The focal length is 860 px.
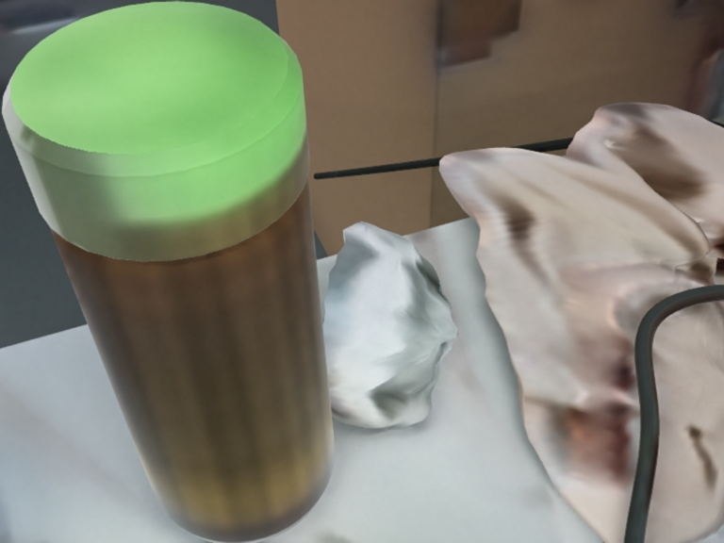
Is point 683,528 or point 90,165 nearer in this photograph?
point 90,165

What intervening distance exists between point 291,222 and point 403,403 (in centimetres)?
14.3

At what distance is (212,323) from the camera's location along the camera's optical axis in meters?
0.23

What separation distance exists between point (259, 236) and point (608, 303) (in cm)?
21.1

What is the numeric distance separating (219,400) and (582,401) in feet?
0.54

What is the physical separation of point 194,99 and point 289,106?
2.3cm

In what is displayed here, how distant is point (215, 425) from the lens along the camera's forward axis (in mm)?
263

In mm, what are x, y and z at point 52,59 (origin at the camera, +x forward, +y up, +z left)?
(218, 54, 79)

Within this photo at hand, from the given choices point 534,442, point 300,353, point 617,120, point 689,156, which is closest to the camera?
point 300,353

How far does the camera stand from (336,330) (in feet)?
1.15

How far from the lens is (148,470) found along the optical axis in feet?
0.99

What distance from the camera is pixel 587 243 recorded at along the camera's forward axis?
0.40 metres

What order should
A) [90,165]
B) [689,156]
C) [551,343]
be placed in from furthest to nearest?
1. [689,156]
2. [551,343]
3. [90,165]

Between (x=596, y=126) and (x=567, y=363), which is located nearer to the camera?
(x=567, y=363)

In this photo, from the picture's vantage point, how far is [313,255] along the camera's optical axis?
0.837 ft

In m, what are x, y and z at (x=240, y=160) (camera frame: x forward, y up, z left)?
(0.199, 0.026, 0.028)

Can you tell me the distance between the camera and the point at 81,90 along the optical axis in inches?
8.21

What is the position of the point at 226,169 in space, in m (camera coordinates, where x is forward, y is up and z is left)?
(0.198, 0.024, 0.031)

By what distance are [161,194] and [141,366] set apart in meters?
0.07

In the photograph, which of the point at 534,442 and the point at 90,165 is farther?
the point at 534,442

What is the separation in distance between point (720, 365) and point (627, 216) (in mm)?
83

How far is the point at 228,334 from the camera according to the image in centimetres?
23.6

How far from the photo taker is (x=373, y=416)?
34.2cm
